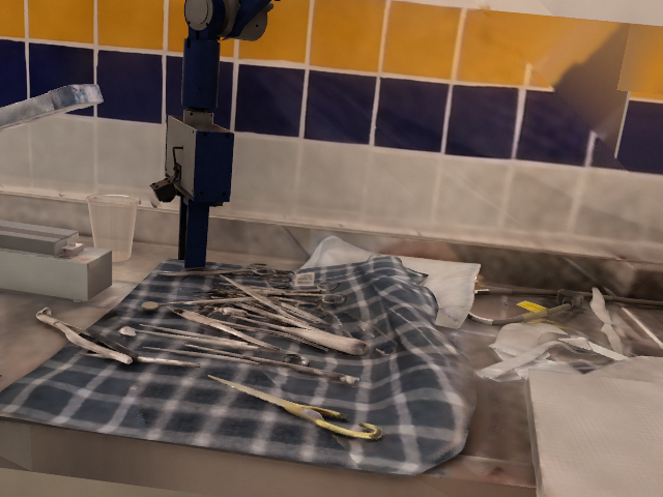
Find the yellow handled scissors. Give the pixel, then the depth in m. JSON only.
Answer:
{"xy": [310, 411], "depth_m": 0.530}

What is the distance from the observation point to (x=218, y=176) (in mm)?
730

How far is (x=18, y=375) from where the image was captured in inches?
22.24

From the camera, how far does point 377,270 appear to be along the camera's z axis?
826mm

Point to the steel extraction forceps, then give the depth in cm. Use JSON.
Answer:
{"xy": [73, 335], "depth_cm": 62.6}

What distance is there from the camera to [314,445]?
49.2cm

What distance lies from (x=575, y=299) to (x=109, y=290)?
2.040 ft

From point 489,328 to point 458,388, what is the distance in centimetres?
22.0

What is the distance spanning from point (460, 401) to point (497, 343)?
0.604ft

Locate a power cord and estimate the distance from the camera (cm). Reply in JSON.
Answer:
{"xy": [567, 295], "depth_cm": 87.1}

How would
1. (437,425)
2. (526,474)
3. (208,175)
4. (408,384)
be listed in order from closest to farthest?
(526,474)
(437,425)
(408,384)
(208,175)

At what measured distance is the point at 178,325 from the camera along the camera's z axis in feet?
2.25

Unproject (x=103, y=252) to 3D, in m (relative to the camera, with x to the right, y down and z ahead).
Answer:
(-0.277, 0.004, 0.755)

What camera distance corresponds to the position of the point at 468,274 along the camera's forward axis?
0.84m

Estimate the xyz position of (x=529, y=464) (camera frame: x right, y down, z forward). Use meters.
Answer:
(0.161, 0.175, 0.506)

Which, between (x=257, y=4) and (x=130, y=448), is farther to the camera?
(x=257, y=4)

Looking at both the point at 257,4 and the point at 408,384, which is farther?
the point at 257,4

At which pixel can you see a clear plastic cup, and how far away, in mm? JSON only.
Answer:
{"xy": [116, 230], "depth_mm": 856}

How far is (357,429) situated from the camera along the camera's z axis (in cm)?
52.2

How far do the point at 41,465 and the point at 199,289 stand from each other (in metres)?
0.32

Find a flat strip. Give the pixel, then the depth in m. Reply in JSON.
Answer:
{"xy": [506, 366], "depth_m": 0.663}

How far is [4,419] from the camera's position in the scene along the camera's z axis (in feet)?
1.61
